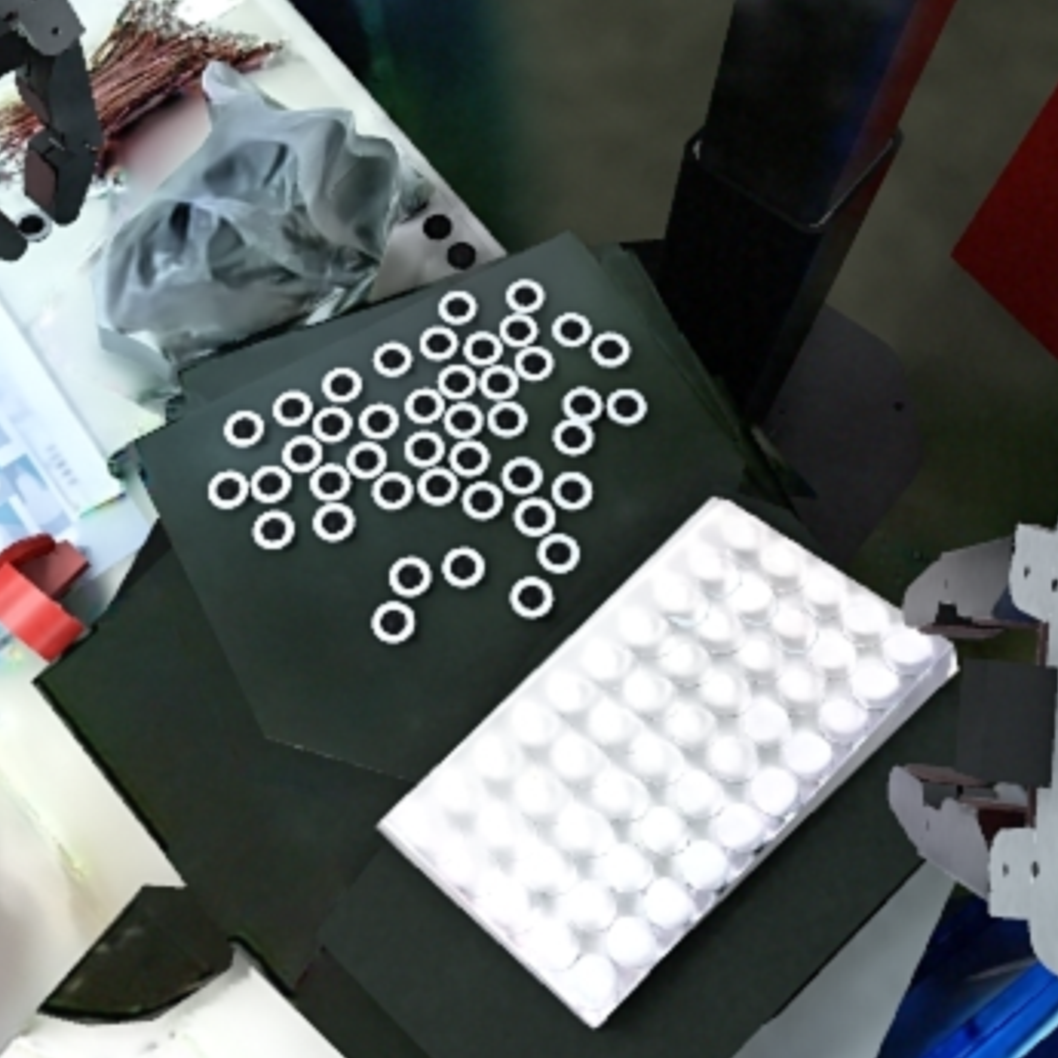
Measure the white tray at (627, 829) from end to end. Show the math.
Real span ≈ 29.5 cm
Edges: (484, 928), (843, 573)
Span in the image = sqrt((843 - 484)^2 + (928 - 573)^2) = 505 px
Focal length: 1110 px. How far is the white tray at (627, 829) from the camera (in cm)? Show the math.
Distance = focal length * real span / span in the image = 1110 * 29.5 / 505 = 64.8 cm
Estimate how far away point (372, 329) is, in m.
0.799
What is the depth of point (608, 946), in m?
0.586
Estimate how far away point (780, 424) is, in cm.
143.2
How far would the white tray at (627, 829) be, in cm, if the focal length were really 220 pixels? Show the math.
Distance = focal length * real span / span in the image = 220 * 29.5 / 505 = 12.9 cm
